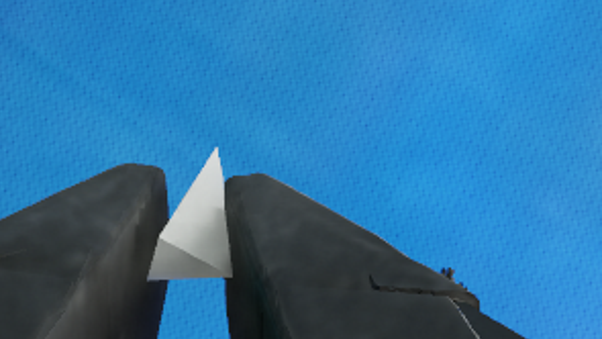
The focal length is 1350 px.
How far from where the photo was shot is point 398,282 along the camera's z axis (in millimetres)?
78

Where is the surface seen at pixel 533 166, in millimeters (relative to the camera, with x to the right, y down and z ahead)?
(61, -1, 354)

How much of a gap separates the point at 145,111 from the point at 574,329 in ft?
0.410

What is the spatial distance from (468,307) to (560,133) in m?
0.286

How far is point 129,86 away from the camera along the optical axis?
35.4 cm

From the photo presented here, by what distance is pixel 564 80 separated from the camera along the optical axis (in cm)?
35.7

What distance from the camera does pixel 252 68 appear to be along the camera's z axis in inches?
14.00

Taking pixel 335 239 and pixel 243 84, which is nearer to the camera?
pixel 335 239

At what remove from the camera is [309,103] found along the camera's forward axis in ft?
1.164

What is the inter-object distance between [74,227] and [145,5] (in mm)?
276

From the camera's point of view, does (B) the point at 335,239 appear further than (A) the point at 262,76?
No

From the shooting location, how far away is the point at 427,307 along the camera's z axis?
0.075 m

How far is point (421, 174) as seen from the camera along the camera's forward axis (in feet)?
1.160

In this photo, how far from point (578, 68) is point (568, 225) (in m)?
0.042

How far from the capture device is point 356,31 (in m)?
0.357

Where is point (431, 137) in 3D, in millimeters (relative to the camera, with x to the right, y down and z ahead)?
(34, -8, 355)
